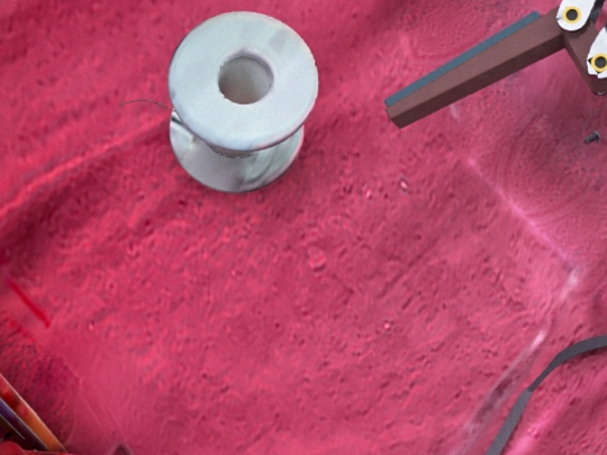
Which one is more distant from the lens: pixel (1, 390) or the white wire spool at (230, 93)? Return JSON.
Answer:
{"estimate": "white wire spool at (230, 93)"}
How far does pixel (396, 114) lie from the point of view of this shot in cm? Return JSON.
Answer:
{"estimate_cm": 40}
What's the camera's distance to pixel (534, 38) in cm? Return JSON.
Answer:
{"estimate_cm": 39}
